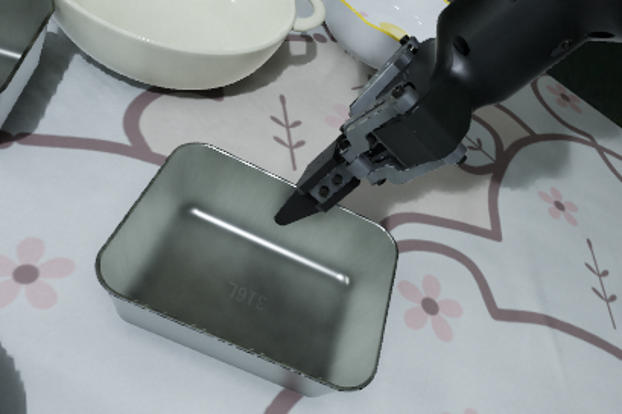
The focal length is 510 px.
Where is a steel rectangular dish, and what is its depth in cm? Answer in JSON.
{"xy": [228, 271], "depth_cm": 28.3}
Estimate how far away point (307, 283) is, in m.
0.299
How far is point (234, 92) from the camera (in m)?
0.376
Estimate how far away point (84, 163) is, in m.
0.290
